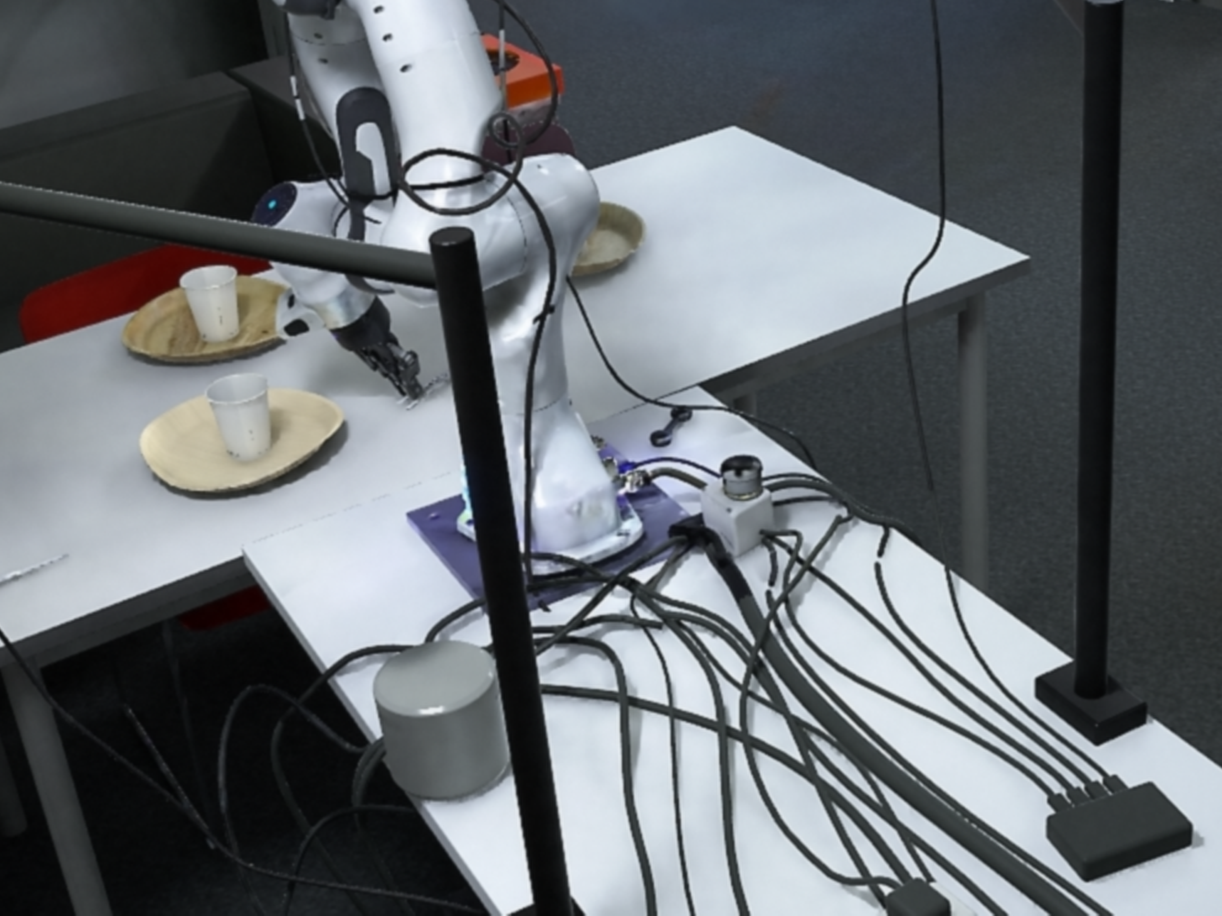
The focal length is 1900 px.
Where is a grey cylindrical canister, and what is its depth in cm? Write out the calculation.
Location: (454, 696)
Edges: (428, 642), (454, 799)
Size in pixels = √((454 − 428)² + (799 − 642)²) = 159 px
Actual size ≈ 14.5 cm
Depth = focal length × actual size / size in pixels = 1900 × 14.5 / 159 = 173.3 cm
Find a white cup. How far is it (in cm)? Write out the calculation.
Location: (212, 293)
Edges: (208, 267), (210, 342)
Size in pixels = √((210 − 208)² + (342 − 267)²) = 75 px
Actual size ≈ 10.9 cm
Depth = focal length × actual size / size in pixels = 1900 × 10.9 / 75 = 276.1 cm
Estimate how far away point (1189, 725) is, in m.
2.891
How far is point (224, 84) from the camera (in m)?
3.968
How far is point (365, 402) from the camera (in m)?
2.473
